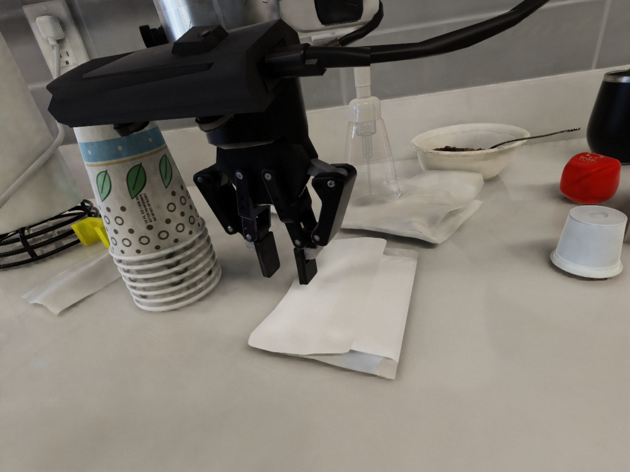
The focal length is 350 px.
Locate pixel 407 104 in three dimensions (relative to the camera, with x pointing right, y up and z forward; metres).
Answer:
(0.156, 0.222, 0.584)

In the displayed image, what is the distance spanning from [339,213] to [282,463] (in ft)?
0.514

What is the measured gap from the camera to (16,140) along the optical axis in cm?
42.8

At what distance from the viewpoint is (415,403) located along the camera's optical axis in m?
0.211

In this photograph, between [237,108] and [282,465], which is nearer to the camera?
[237,108]

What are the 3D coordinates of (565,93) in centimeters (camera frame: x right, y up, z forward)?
(41.0, 23.3, 56.8)

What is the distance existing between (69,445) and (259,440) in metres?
0.124

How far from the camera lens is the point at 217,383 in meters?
0.245

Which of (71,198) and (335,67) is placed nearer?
(335,67)

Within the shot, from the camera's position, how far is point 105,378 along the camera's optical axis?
0.264m

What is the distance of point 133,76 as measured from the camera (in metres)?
0.146

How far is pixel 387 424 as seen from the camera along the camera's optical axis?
0.663ft

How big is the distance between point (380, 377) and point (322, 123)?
1.552 ft

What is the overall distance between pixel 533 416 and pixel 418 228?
0.195 metres

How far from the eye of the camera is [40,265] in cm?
45.4

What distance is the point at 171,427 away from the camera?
0.220 meters

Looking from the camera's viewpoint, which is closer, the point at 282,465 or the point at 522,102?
the point at 282,465
